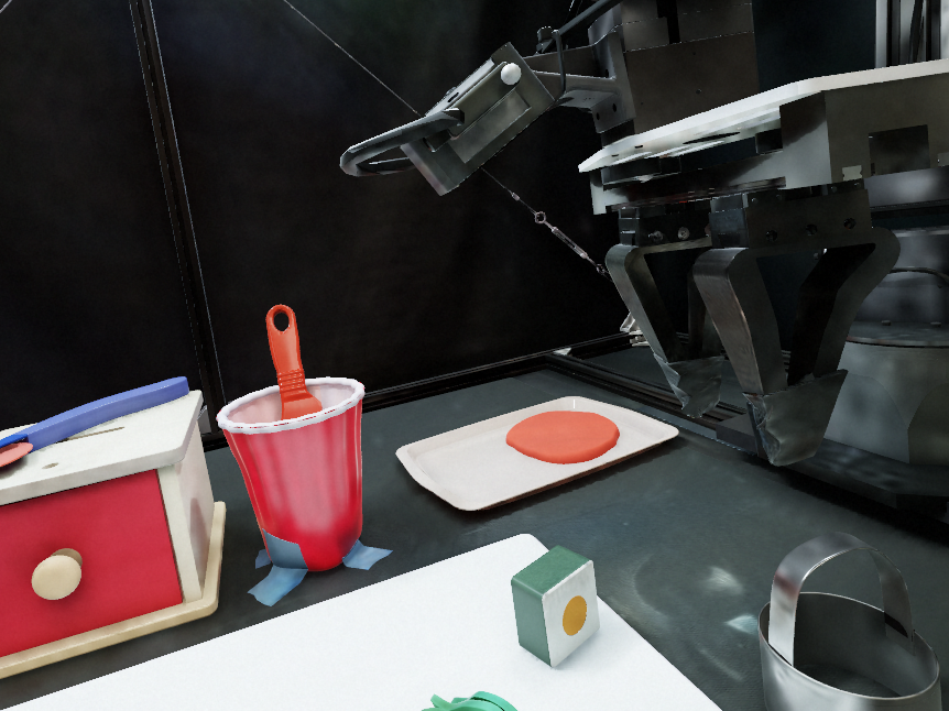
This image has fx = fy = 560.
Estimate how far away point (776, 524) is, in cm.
34.9
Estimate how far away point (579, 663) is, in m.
0.259
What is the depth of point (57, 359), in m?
0.610
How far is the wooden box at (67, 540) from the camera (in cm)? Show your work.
Real size ≈ 12.5 cm
Endpoints: (40, 449), (101, 649)
Apparent size = sqrt((101 - 40)^2 + (649 - 449)^2) = 209 px
Distance = focal length * real size / apparent size = 560 * 12.5 / 209 = 33.5 cm
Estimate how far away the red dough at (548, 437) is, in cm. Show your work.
Real size ≈ 9.8 cm
Endpoints: (506, 437), (618, 437)
Apparent size = 618 - 506 = 112 px
Distance = focal length * real size / apparent size = 560 * 9.8 / 112 = 49.0 cm
